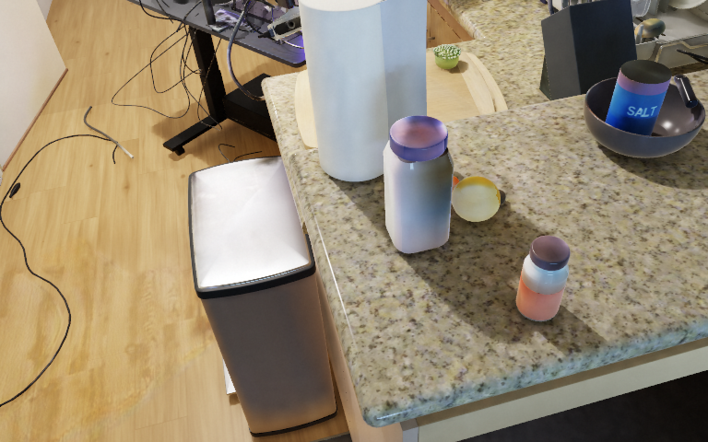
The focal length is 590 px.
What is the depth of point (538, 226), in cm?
83.1
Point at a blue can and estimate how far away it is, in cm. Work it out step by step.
Position in the image: (629, 101)
Opposite edges: (615, 88), (662, 104)
Apparent size = √((662 - 615)² + (104 - 88)²) = 50 px
Physical size ≈ 7.3 cm
Distance from the camera = focal length · physical size / apparent size = 590 · 7.3 / 50 = 86.1 cm
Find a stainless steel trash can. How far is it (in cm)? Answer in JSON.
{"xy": [258, 325], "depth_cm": 131.1}
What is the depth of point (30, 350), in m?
1.91
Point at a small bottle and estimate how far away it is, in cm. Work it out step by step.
Position in the image: (541, 284)
Opposite edges: (520, 273), (565, 283)
Apparent size = √((565 - 520)² + (283 - 273)²) = 46 px
Physical size ≈ 5.0 cm
Distance from the camera = focal length · physical size / apparent size = 590 · 5.0 / 46 = 64.1 cm
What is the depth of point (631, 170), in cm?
90.5
